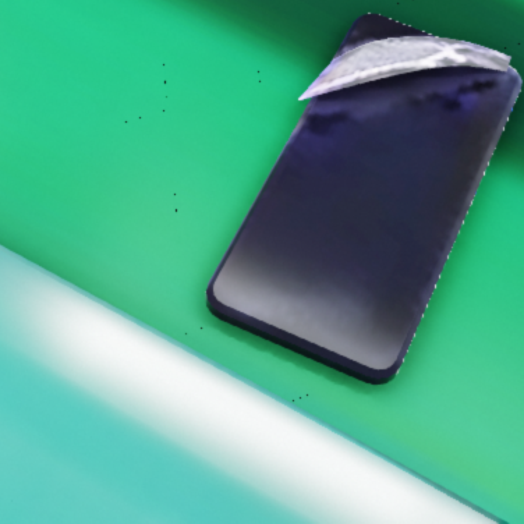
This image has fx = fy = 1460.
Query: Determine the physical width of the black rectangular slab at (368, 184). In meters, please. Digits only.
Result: 0.080
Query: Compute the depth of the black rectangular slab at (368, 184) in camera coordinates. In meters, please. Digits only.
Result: 0.599
